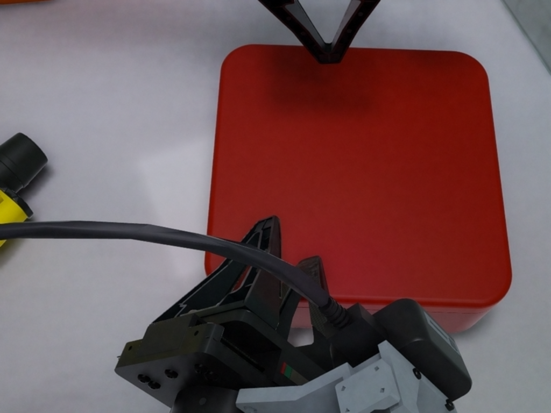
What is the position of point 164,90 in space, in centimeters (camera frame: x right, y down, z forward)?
(-8.6, -9.1, 50.6)

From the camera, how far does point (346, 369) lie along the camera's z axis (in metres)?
0.234

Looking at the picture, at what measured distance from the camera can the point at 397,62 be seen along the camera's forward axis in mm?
440

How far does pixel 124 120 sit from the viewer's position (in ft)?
1.620

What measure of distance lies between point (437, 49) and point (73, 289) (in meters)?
0.335

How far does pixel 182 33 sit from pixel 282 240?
0.230 metres

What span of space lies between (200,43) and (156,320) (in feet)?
0.928

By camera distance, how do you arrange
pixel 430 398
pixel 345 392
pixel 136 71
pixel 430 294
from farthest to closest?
pixel 136 71, pixel 430 294, pixel 430 398, pixel 345 392

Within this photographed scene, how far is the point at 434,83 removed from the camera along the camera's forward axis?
434 mm

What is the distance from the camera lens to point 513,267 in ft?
1.471

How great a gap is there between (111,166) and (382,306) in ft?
0.742

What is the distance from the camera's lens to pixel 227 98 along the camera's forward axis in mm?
427

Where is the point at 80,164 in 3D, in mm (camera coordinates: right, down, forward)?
(-143, -31, 477)

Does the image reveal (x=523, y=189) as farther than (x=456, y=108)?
Yes

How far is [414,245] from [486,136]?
0.303ft

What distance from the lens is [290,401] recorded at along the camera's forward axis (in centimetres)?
24.1

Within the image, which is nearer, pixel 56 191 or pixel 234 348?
pixel 234 348

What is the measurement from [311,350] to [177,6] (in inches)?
13.42

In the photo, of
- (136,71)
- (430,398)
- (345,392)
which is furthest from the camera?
(136,71)

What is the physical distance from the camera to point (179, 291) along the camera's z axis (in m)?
0.439

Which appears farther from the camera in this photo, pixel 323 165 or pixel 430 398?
pixel 323 165

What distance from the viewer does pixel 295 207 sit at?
0.395m

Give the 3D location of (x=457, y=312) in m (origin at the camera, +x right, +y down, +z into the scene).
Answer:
(0.107, 0.062, 0.382)
